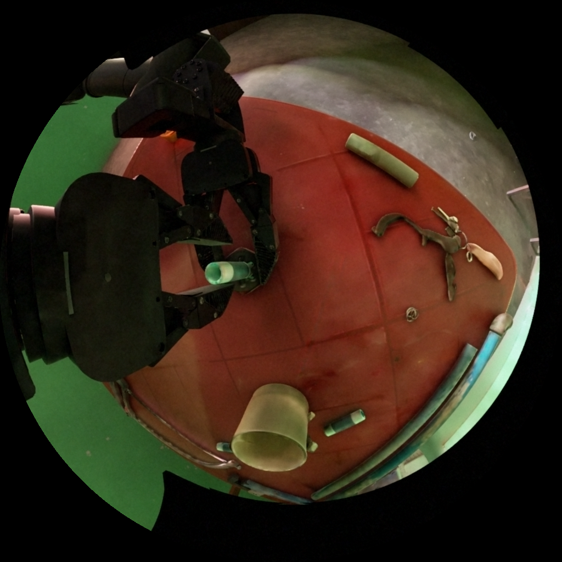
distance from the pipe nipple at 218,276 to the hacksaw at 122,381 is roughly 45 centimetres
Relative to the camera, the hacksaw at 122,381 is deeper than the short pale green pipe at 355,145 by 13 centimetres.
Along the camera's viewing axis, the pipe nipple at 218,276 is 19 centimetres out.
As for the large cylindrical container at 284,430 and the long green pipe at 429,406, the farther away is the long green pipe.
Between the spot at 174,189 and the spot at 371,201, the lens is nearest to the spot at 371,201.
Checking the spot at 286,245 against the spot at 254,231, the farther from the camera turns out to be the spot at 286,245.
The distance between the camera and the blue pipe at 486,350 comes out to 18 centimetres.
